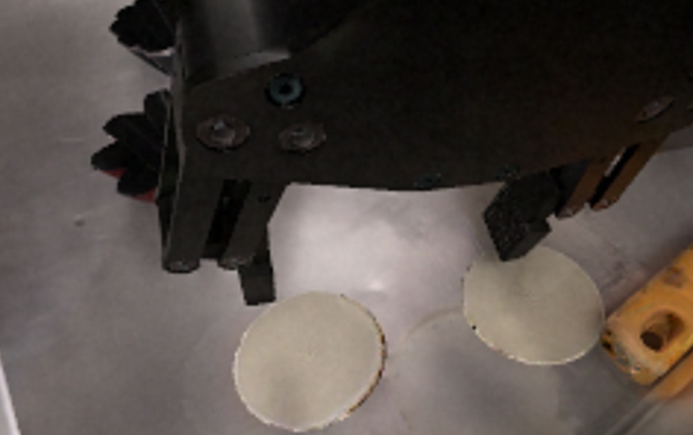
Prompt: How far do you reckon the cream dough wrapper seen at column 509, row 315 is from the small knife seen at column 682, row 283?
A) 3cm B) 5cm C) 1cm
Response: B) 5cm

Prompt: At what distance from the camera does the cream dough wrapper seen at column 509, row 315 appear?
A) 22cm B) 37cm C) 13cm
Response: C) 13cm

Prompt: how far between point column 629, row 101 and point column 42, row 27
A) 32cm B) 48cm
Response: A) 32cm

